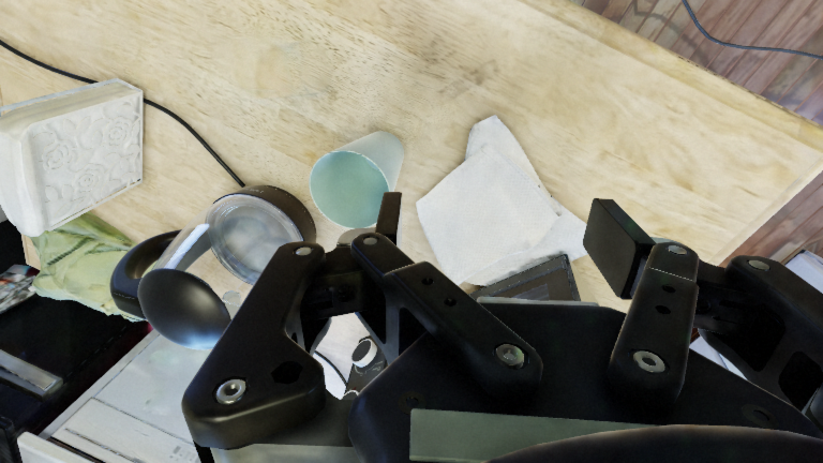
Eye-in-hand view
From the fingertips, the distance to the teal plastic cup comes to 34.4 cm.
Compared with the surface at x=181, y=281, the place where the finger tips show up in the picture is higher.
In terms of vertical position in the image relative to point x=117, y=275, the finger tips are further up.
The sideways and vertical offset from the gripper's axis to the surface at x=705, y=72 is 25.8 cm to the right and 2.1 cm up.
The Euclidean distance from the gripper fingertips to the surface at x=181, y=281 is 37.4 cm.
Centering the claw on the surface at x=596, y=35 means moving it 14.6 cm to the right and 5.3 cm up.
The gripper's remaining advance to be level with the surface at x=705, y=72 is 29.5 cm.
